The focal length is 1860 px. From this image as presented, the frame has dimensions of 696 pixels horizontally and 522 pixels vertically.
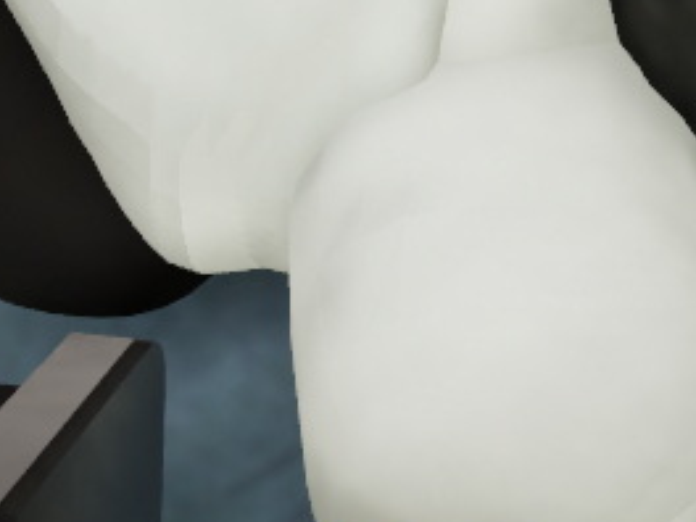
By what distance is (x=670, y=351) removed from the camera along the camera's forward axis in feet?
0.390

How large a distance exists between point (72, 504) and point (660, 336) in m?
0.041

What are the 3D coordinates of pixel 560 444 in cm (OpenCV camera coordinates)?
(1.4, 1.2, 11.8)

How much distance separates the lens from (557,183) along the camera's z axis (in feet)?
0.410

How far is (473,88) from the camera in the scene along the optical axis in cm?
13.2

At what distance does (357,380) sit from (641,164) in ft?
0.085

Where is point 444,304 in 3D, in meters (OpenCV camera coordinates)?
(0.006, 0.003, 0.118)

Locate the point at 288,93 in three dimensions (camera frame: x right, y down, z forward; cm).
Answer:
(-0.4, -1.2, 13.3)

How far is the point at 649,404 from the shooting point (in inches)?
4.65

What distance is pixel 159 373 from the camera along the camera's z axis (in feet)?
0.491

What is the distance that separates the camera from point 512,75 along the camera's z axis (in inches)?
5.22

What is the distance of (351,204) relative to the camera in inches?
5.06

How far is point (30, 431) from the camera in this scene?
0.128 m

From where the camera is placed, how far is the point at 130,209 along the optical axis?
145 millimetres
